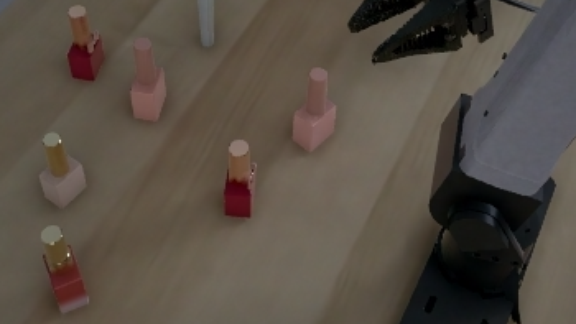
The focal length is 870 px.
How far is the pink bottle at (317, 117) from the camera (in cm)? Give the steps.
Actual size ≈ 4.9 cm
Endpoints: (294, 141), (332, 103)
Size in the image = √((332 − 294)² + (141 − 103)²) = 54 px
Depth = focal length × actual size ÷ size in the image = 870 × 4.9 ÷ 54 = 78.9 cm
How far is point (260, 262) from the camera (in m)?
0.689
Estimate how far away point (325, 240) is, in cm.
70.3
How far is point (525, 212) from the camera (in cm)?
56.8
